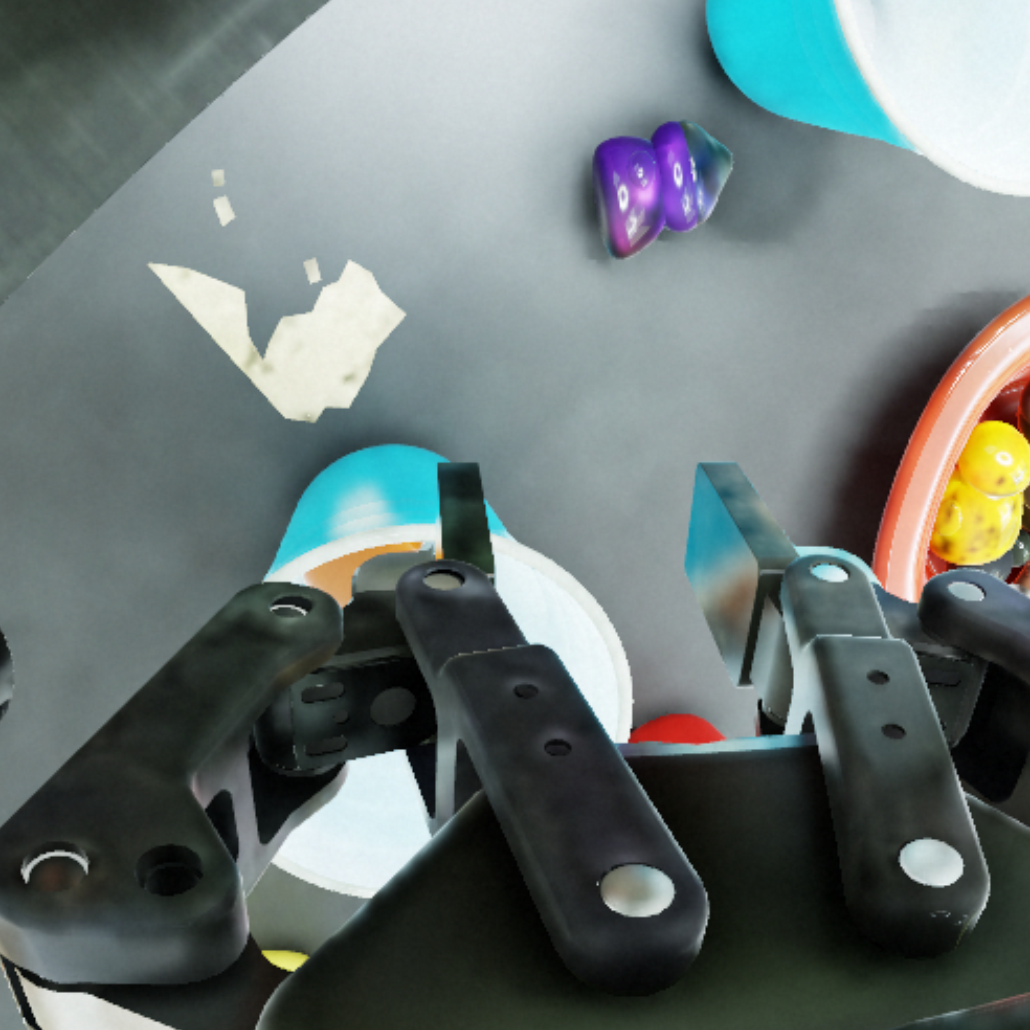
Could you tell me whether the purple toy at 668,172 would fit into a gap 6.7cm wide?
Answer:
Yes
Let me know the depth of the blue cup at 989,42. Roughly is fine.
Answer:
24cm
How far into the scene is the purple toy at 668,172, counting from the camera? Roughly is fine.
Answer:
28cm
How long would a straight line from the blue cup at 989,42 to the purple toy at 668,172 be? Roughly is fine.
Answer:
10cm
